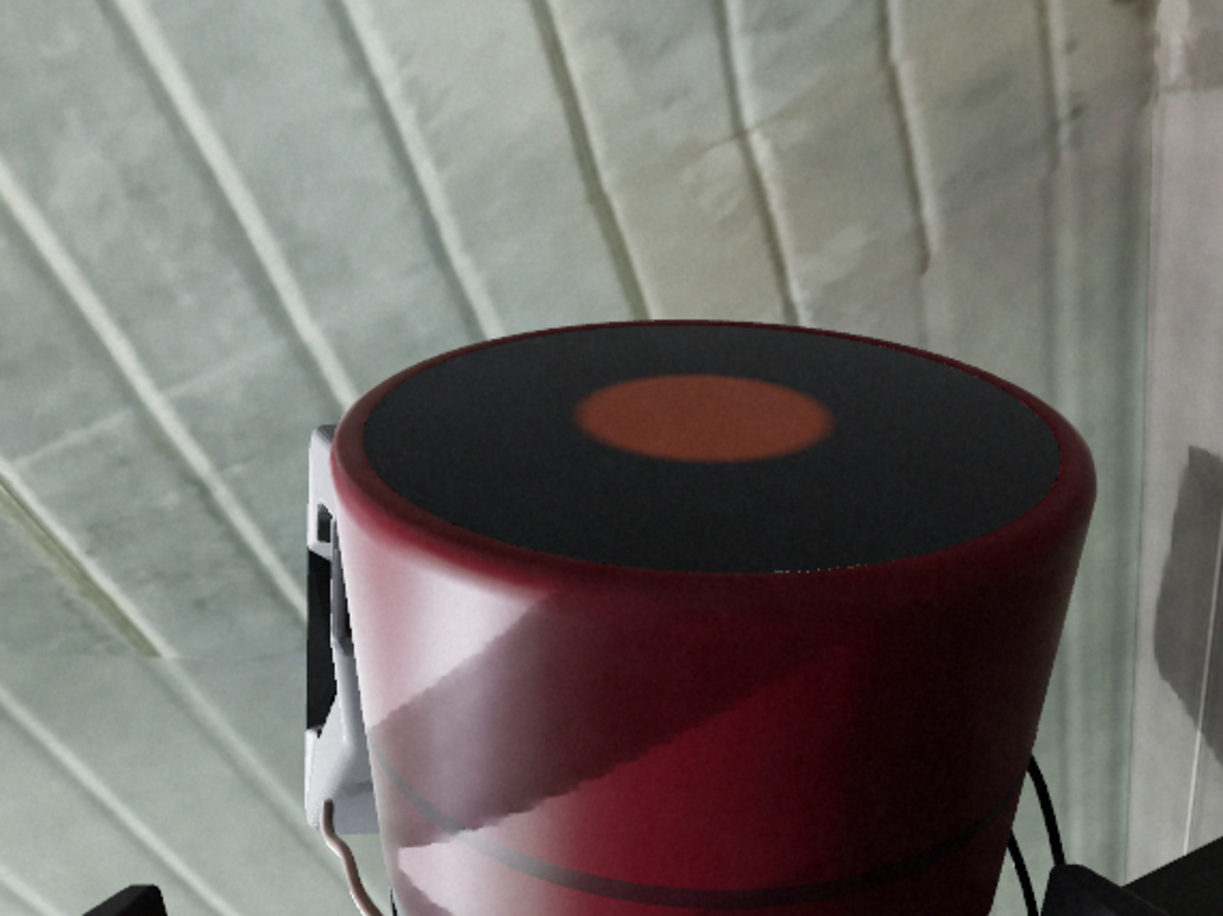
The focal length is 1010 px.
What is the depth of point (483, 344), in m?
0.11
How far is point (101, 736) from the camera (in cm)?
46.3
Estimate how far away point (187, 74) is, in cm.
32.5
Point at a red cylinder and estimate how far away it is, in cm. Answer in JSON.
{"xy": [743, 537], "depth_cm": 6.9}
